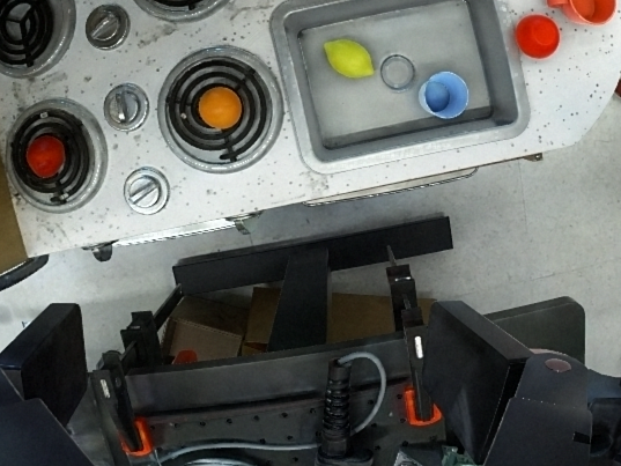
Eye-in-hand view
So how far away from us is the red tomato near (x=530, y=36) in this picture? 48.5 cm
So how far away from us is the orange cup near (x=574, y=1) in this picture? 50.0 cm
So how far away from us is the red fruit near (x=45, y=154) in this picture? 50.6 cm
